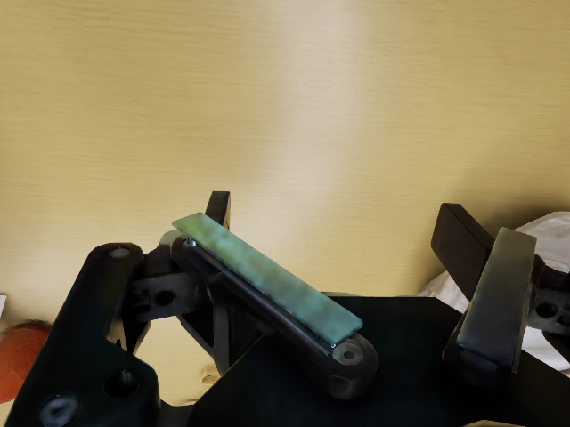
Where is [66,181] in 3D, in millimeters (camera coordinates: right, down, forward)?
(-212, -32, 377)

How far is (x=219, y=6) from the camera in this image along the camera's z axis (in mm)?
315

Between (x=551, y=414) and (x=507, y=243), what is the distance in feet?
0.16

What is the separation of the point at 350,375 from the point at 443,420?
0.02 m

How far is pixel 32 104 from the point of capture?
34.1 centimetres

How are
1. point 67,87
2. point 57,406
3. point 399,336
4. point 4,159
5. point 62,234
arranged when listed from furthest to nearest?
point 62,234
point 4,159
point 67,87
point 399,336
point 57,406

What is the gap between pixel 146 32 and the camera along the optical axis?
32.0 cm

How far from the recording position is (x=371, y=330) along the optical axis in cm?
8.9

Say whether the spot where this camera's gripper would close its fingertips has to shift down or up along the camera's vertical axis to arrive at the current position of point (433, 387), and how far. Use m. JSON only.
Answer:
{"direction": "down", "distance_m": 0.038}

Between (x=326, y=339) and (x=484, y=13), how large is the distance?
36.4 centimetres

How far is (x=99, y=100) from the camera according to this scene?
343 mm

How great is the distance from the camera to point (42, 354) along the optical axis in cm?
7.3

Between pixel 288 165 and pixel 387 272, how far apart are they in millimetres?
183

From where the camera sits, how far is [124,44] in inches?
12.73

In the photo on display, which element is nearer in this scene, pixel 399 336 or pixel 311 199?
pixel 399 336

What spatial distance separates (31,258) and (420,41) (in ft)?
1.46

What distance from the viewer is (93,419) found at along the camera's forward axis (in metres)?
0.06

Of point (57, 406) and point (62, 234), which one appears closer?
point (57, 406)

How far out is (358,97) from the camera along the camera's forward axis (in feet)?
1.18

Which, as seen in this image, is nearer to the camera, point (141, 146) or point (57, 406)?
point (57, 406)

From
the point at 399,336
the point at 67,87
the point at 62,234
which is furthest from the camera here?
the point at 62,234

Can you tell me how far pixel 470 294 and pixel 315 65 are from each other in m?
0.27

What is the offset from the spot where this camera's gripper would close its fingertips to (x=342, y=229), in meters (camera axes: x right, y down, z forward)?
(0.043, 0.021, 0.255)

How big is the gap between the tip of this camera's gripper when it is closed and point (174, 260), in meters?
0.08

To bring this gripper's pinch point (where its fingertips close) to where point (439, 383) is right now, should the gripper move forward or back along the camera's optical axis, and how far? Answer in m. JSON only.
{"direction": "back", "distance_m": 0.096}

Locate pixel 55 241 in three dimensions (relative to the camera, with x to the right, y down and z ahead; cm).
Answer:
(-24.1, 2.9, 40.8)

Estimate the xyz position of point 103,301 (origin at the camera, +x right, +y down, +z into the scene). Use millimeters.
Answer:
(-41, 20, 87)
